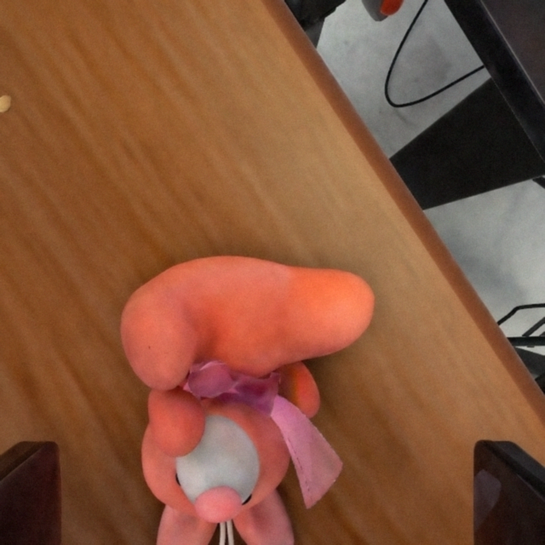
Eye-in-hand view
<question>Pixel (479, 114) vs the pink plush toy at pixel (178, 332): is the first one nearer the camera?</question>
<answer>No.</answer>
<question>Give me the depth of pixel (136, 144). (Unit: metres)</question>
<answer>0.108 metres.</answer>
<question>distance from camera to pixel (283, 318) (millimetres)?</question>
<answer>84 millimetres.</answer>
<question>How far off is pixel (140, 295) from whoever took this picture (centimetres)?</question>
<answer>7.3 centimetres.</answer>
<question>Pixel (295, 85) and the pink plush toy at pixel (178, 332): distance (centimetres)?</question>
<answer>7.5 centimetres.</answer>
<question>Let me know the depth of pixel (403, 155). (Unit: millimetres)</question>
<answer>471 millimetres.</answer>
